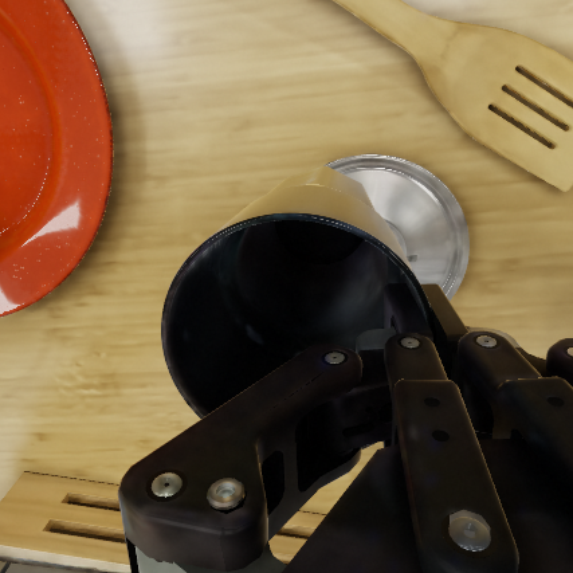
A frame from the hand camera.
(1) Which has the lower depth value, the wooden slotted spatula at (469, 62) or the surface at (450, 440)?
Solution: The surface at (450, 440)
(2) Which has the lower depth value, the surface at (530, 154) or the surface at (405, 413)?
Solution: The surface at (405, 413)
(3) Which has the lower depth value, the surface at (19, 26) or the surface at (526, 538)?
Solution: The surface at (526, 538)
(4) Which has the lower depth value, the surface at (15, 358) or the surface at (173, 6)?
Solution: The surface at (173, 6)
